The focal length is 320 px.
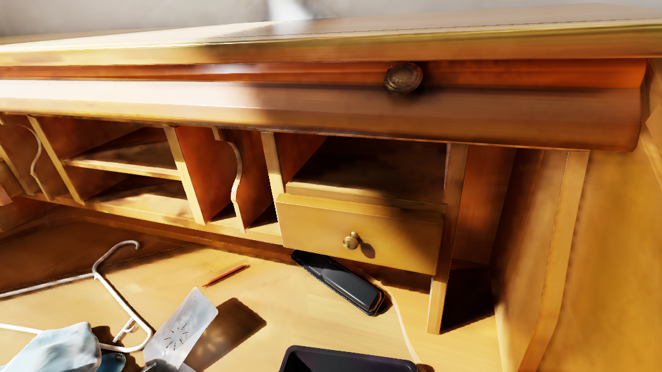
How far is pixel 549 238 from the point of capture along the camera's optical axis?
302 millimetres

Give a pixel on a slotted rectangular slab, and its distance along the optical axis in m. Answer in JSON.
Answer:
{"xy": [157, 350], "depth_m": 0.477}

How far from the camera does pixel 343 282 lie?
0.539 m

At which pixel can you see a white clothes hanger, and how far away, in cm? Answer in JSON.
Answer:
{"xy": [140, 322], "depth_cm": 52.8}

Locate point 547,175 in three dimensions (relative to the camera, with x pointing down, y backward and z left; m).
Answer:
(-0.011, -0.326, -0.222)

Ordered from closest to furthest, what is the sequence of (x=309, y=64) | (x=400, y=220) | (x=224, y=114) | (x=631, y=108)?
1. (x=631, y=108)
2. (x=309, y=64)
3. (x=224, y=114)
4. (x=400, y=220)

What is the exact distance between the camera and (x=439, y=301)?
425 mm

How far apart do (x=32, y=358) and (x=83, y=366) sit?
0.071 m

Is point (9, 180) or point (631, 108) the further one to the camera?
point (9, 180)

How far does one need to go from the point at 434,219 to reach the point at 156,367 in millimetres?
444

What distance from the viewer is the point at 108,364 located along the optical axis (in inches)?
18.62

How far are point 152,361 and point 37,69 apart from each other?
42.7cm

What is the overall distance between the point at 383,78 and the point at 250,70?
0.129 meters

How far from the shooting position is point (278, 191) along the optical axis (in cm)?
41.8

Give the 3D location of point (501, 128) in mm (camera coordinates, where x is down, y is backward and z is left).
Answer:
(-43, -239, -129)

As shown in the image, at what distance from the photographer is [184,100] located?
1.077 ft

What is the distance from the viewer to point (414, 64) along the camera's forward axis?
25.5 cm

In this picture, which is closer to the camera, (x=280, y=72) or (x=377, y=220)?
(x=280, y=72)

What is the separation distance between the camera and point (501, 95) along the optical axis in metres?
0.242
